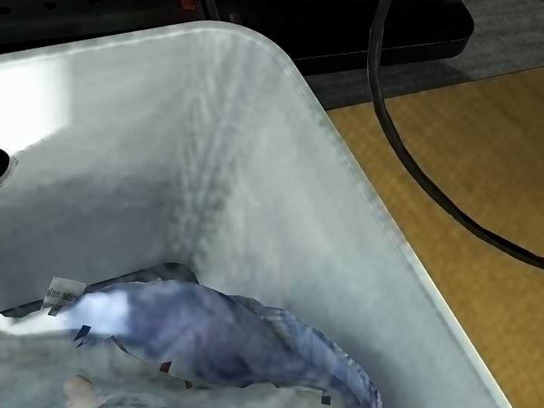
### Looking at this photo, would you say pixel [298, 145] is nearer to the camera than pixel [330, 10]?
yes

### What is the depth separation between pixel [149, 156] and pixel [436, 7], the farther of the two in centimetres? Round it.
22 centimetres

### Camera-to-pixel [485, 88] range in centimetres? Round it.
55 centimetres

